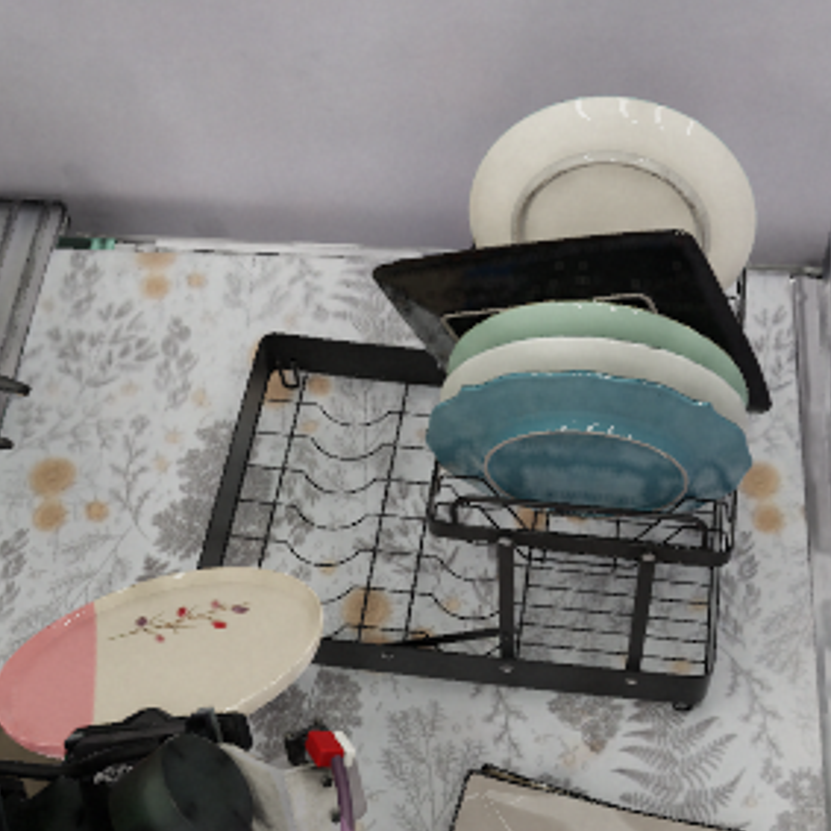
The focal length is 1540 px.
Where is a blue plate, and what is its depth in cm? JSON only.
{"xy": [559, 456], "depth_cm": 96.9}
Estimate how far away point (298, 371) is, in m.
1.355
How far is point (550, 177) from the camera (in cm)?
105.4
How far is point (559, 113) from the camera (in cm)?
103.6
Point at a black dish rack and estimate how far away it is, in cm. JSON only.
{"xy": [365, 656], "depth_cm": 118.2}
